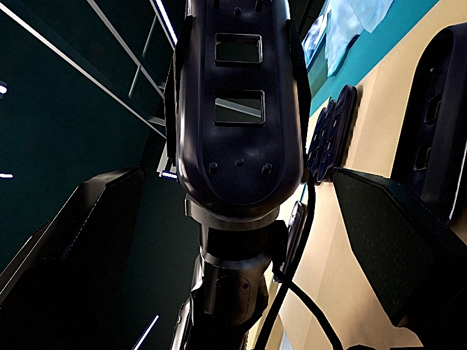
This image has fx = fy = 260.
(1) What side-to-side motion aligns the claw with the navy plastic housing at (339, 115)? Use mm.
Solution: 166 mm right
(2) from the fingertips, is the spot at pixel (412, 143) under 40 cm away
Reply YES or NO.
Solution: YES
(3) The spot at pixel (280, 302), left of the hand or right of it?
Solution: right
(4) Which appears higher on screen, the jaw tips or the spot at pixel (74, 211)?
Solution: the jaw tips
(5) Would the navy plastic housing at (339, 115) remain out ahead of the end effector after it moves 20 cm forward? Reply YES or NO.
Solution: YES
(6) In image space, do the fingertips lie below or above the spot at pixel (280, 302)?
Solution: above
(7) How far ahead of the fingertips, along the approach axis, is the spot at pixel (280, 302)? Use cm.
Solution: 1.2 cm
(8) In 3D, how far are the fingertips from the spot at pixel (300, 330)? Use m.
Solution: 0.317 m
